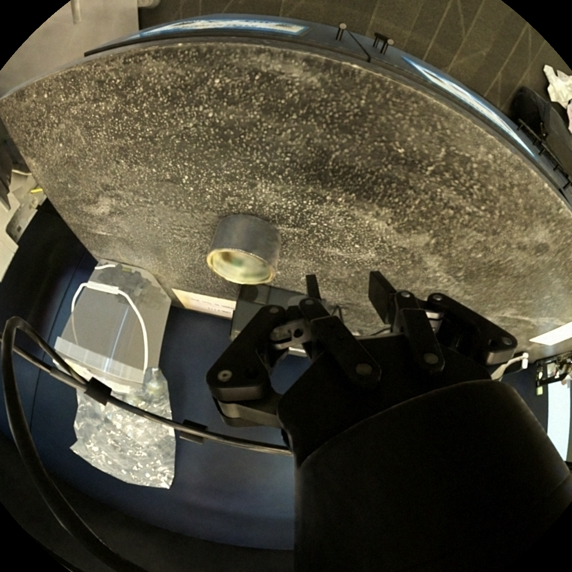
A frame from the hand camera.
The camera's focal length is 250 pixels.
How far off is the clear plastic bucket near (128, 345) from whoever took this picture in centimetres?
38.8 centimetres
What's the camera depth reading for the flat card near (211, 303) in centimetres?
56.4 centimetres
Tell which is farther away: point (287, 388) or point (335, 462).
Point (287, 388)
